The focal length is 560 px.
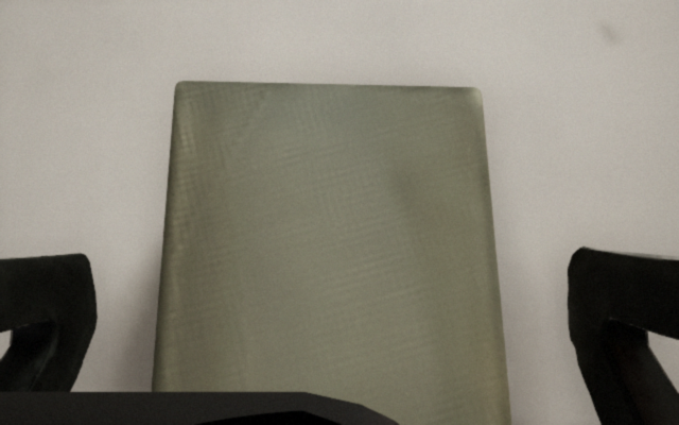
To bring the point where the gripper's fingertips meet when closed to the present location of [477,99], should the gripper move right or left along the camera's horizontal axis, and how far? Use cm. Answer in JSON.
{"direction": "right", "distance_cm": 2.5}

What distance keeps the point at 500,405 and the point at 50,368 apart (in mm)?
67

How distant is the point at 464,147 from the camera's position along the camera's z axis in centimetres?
9.3

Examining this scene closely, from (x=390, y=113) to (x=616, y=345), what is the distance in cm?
5.1

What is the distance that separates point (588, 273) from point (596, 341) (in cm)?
1.1

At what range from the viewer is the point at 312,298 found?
0.085 meters

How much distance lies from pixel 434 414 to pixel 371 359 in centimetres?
1.2

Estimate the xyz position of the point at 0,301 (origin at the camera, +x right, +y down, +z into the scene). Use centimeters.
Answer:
(-4.4, 1.1, 7.2)

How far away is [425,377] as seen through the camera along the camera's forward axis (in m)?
0.081

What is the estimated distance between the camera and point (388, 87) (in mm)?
96

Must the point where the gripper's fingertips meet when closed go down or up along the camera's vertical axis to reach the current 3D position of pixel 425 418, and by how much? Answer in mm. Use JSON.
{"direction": "down", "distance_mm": 17}

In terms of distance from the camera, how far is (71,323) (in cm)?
9.1

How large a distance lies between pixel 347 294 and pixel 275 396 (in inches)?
2.68

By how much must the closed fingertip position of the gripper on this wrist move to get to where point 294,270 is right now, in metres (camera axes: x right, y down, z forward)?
(-0.005, -0.004, -0.013)

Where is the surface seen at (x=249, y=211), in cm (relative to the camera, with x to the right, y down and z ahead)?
(-1.4, 0.0, 8.9)

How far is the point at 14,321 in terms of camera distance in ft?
0.247

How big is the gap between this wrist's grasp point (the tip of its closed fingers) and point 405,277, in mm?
18

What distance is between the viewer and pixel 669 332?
6.9 centimetres

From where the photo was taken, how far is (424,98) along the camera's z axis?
95 mm

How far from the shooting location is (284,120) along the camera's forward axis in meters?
0.094

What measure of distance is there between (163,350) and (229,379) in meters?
0.011

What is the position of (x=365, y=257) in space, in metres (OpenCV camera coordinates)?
(0.004, 0.007, 0.087)
